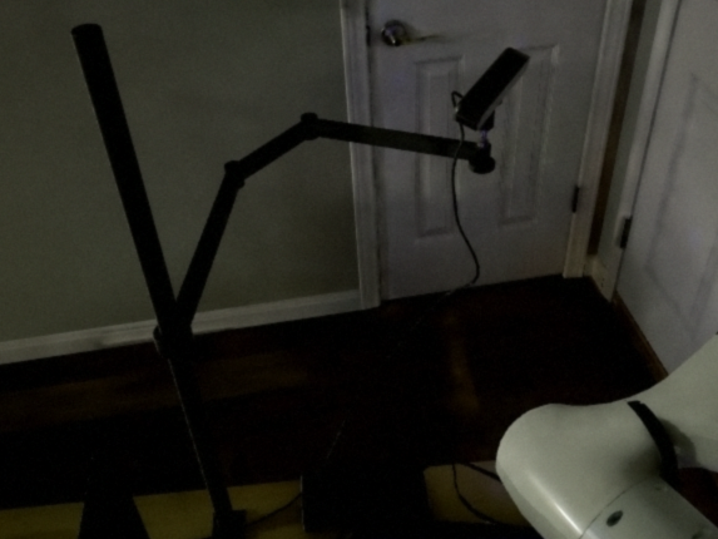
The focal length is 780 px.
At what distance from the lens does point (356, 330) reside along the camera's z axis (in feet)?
7.95

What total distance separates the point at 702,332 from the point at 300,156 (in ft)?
3.71

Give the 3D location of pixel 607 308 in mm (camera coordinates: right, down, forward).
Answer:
(779, 124, 2436)

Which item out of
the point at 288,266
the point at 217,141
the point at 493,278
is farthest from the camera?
the point at 493,278

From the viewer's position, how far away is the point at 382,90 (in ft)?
6.64

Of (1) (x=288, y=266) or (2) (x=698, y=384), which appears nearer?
(2) (x=698, y=384)

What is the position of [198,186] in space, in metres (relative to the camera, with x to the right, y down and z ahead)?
(-0.436, -0.227, 2.111)

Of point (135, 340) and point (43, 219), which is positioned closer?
point (43, 219)

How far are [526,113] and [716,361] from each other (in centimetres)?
158.2

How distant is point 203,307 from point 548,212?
3.608 feet

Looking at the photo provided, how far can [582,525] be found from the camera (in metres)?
0.64

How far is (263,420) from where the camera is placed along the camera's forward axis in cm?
217.5

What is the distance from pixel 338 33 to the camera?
1.90 metres

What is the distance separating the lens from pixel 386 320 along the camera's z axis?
2.45 m

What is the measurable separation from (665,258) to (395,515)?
1305 mm

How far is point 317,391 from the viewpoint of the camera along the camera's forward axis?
224.4 cm

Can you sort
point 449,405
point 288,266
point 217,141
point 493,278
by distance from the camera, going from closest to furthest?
point 217,141 < point 449,405 < point 288,266 < point 493,278

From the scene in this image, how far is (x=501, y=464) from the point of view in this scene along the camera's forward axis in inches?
27.97

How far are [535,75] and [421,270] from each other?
0.70 m

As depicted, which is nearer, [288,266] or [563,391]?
[563,391]

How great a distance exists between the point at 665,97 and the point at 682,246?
37.8 cm

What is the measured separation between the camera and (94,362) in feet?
7.80

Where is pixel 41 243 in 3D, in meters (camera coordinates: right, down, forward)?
(-0.879, -0.071, 2.150)
